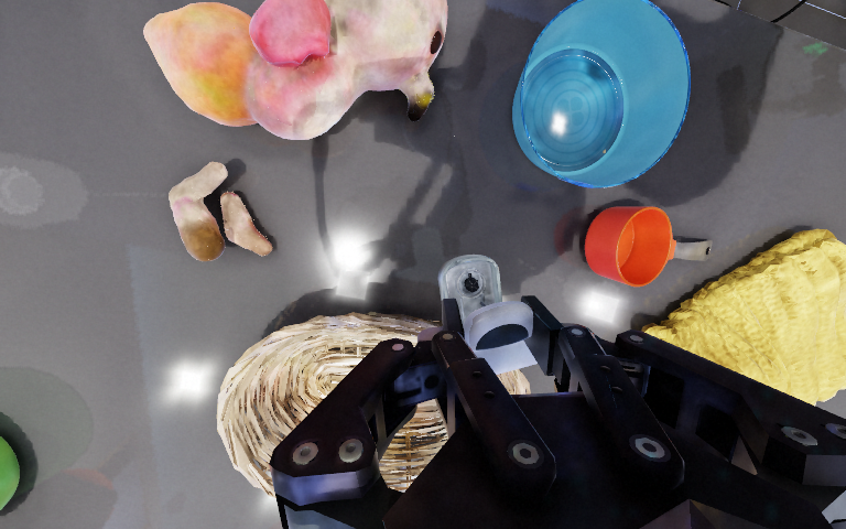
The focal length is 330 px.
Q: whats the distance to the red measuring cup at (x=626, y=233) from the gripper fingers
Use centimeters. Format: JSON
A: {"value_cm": 19.3}
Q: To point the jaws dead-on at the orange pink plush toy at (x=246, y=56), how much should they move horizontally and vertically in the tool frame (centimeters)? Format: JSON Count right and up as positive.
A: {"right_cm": -12.8, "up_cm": 12.8}
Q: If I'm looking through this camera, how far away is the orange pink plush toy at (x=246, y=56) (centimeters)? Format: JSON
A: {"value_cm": 17.6}
